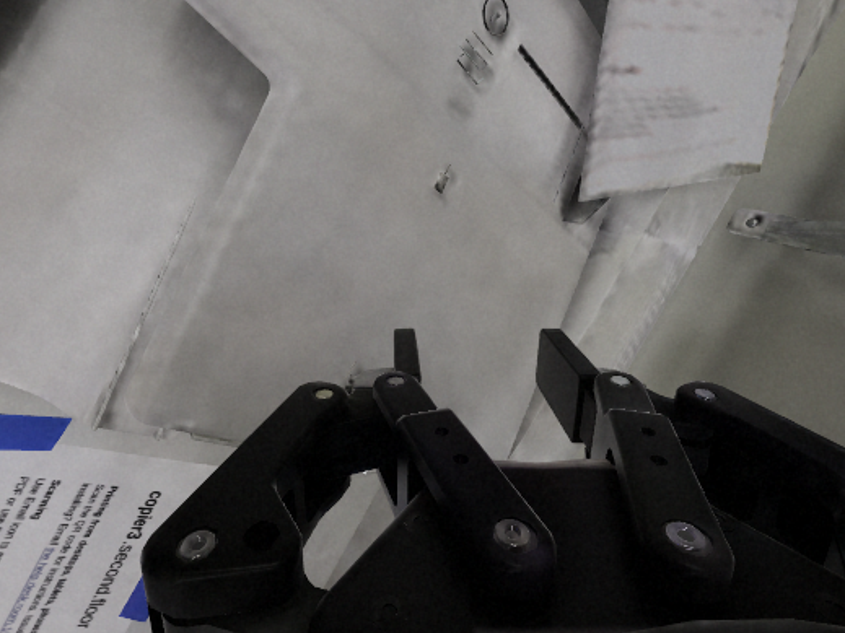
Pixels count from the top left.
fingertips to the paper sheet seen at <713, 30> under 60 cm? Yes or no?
yes
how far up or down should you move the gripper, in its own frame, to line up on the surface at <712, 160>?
up: 6.1 cm
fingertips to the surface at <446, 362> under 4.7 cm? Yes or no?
no
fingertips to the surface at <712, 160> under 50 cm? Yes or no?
yes
